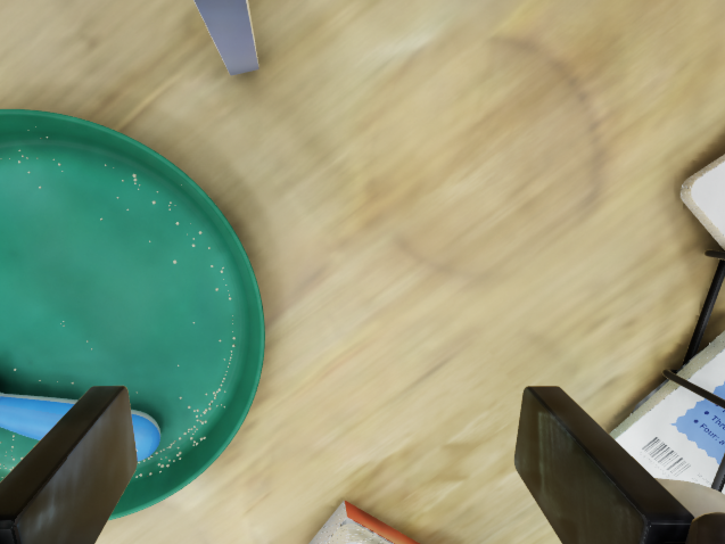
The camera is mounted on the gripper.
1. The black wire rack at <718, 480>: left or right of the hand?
Right.
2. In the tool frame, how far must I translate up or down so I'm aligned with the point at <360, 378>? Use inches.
2.2 in down.
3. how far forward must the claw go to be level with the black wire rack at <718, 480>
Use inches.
About 2.6 in.
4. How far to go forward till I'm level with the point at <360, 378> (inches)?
About 4.2 in.
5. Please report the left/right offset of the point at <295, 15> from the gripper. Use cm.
1.1 cm left.
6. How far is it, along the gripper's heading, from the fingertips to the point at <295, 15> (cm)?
About 11.4 cm.
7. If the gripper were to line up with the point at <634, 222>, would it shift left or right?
Right.
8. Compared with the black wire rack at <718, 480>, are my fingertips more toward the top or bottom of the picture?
Top.
